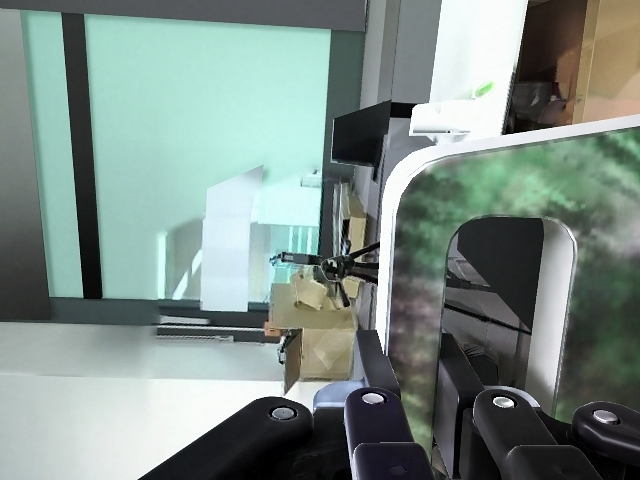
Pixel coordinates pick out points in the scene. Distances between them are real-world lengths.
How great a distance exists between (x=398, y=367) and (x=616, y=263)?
5.8cm

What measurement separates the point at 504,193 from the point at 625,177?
28 millimetres

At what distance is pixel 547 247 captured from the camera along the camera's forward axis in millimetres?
161

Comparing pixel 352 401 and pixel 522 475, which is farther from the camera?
pixel 352 401

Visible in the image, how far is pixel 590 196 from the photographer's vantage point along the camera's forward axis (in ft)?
0.463

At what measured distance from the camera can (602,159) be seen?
139mm

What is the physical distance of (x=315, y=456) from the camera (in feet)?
0.381

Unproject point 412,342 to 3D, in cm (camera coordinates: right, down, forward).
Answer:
(2.3, 2.5, 15.0)

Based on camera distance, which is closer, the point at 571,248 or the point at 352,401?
the point at 352,401

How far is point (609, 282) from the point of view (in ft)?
0.482

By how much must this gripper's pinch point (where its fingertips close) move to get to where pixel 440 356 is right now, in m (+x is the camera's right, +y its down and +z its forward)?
(0.008, -0.006, -0.018)

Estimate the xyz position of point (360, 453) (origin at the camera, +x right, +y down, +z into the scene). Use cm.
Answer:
(0.7, 3.4, 9.8)

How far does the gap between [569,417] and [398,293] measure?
0.185ft

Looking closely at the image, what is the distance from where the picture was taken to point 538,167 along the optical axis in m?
0.139

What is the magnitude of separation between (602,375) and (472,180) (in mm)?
61

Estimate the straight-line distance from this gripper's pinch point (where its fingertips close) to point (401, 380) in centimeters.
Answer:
1.8

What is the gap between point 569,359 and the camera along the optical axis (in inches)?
5.98

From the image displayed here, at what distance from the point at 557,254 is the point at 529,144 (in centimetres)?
3.3

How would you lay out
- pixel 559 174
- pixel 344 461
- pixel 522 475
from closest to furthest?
1. pixel 522 475
2. pixel 344 461
3. pixel 559 174

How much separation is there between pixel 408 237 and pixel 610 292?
52mm

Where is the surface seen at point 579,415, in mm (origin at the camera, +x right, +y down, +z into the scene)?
(51, 35, 121)

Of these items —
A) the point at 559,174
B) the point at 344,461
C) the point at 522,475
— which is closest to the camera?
the point at 522,475

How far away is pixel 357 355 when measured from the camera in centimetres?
16.0

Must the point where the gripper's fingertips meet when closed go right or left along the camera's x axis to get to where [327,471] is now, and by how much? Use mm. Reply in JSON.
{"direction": "left", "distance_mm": 21}

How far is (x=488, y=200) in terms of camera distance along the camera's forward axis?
141mm

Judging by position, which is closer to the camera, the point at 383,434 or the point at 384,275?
the point at 383,434
